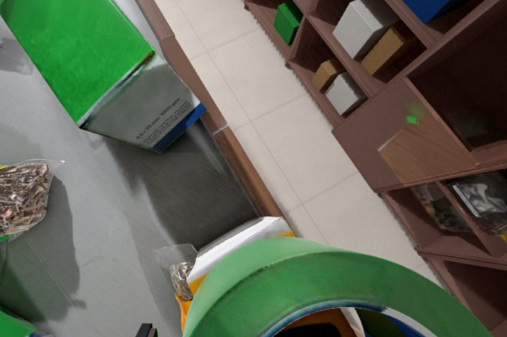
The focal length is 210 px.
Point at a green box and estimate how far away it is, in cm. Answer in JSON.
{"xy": [119, 62], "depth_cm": 12.2}
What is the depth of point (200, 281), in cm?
10.9
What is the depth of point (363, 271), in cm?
6.4
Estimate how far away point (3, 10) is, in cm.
14.7
